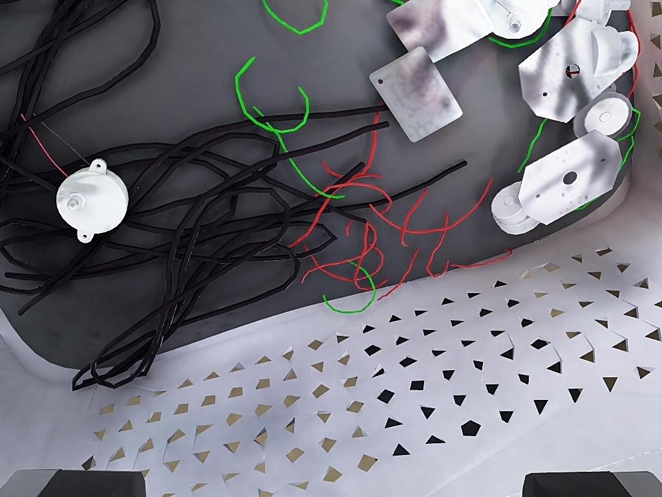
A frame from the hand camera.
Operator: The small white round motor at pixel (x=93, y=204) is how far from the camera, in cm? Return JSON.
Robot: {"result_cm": 37.2}
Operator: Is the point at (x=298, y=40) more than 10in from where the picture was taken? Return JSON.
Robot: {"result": true}
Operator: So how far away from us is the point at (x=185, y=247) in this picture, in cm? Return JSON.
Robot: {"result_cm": 42.0}
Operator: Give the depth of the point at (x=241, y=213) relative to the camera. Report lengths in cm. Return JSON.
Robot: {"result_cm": 42.5}
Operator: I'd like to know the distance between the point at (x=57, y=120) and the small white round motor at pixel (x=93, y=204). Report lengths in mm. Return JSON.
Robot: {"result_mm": 52}
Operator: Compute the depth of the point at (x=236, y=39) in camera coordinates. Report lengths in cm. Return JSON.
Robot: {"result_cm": 38.2}
